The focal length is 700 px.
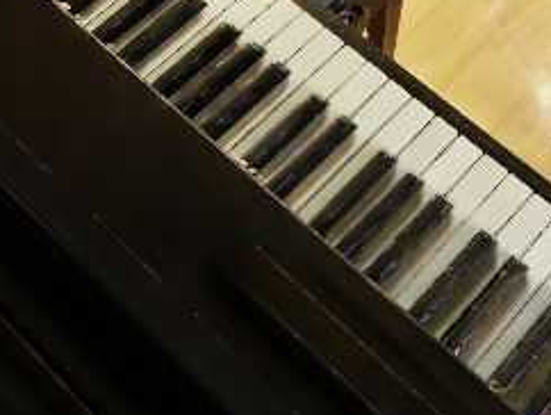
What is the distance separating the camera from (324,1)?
91.5 centimetres

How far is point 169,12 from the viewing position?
1.869 feet

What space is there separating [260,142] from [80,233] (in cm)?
26.4

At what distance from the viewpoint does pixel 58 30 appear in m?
0.476

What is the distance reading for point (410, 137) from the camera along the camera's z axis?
51.9 centimetres

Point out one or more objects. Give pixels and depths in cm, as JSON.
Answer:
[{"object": "white key", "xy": [426, 142], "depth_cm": 51.6}]

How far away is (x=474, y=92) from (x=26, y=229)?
123.4 cm

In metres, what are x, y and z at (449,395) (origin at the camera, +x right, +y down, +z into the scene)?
(0.091, 0.099, 0.361)

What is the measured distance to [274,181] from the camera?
51.1 centimetres

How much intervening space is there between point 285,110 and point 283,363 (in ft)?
0.844

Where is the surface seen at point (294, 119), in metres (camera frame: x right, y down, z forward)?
(0.015, -0.065, 0.524)

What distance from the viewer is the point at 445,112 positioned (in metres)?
0.546

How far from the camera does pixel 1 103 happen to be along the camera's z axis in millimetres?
390

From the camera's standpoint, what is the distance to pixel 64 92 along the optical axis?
1.392 ft
